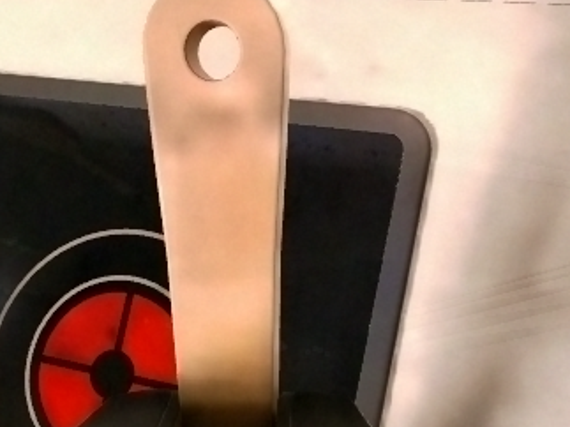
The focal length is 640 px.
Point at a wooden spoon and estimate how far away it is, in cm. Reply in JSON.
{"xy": [239, 380], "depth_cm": 10.1}
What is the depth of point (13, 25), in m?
0.227
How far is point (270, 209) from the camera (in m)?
0.092
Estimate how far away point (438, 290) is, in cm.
17.9
